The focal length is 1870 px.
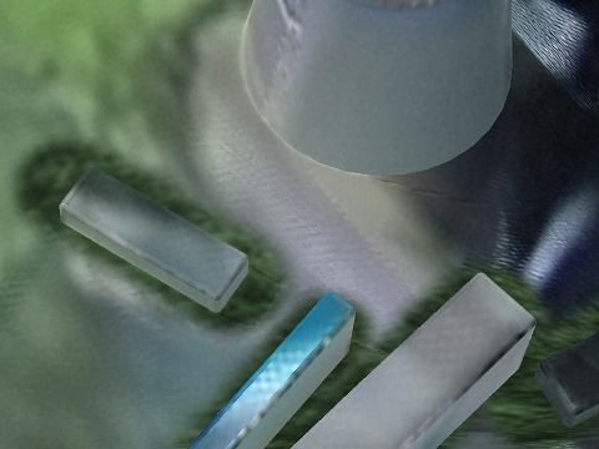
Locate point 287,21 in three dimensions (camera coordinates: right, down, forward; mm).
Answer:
(-2, -40, 370)

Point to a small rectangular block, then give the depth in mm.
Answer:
(238,428), 344 mm

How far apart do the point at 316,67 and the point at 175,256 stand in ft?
0.154

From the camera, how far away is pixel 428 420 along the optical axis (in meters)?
0.343

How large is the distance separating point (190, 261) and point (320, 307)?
0.032 m

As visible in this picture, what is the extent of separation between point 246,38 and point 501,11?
0.058 meters

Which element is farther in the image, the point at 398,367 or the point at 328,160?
the point at 328,160

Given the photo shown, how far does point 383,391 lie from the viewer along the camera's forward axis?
1.134 feet

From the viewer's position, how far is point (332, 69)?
36.9cm

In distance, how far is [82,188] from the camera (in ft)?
1.244

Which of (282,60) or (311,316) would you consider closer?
(311,316)

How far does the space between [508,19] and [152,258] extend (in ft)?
0.286

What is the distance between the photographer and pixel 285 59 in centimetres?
37.8

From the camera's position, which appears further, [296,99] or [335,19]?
[296,99]

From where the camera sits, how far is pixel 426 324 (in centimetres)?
35.3

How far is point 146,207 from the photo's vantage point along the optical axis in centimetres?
37.8

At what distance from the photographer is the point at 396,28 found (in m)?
0.356

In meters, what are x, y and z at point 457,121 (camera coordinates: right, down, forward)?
(0.032, -0.021, 0.385)
